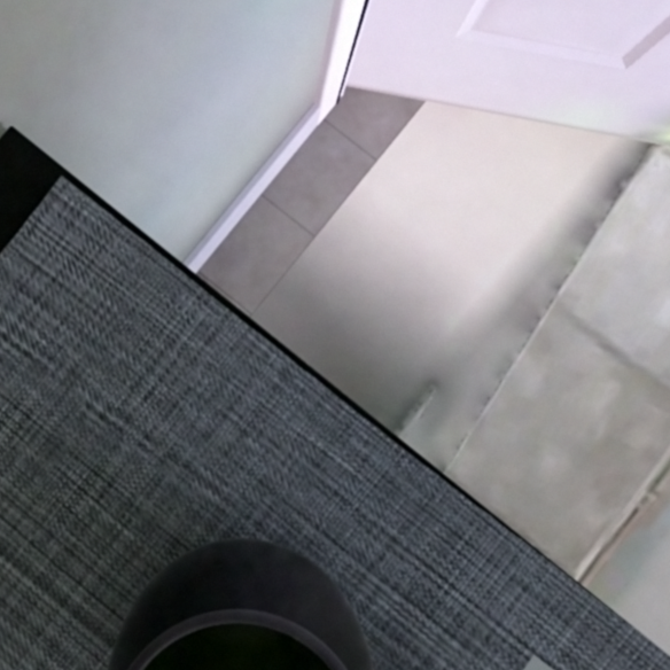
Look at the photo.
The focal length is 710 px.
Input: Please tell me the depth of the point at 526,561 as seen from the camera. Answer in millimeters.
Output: 359 millimetres
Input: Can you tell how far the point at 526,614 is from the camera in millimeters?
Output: 358 millimetres
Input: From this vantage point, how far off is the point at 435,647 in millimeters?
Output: 352 millimetres
